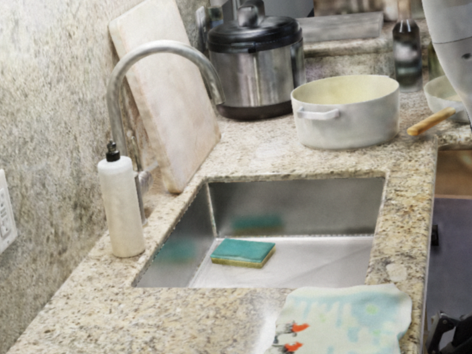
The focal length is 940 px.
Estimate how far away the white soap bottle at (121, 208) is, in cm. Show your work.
Real span: about 17.8 cm
Opposite edges: (114, 161), (129, 256)
Span in pixels = sqrt((129 - 114)^2 + (256 - 161)^2) = 96 px
Distance = focal length * real span / span in pixels = 940 * 17.8 / 96 = 174.3 cm
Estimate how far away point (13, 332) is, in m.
1.455
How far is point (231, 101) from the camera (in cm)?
240.5
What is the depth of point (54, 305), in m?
1.558
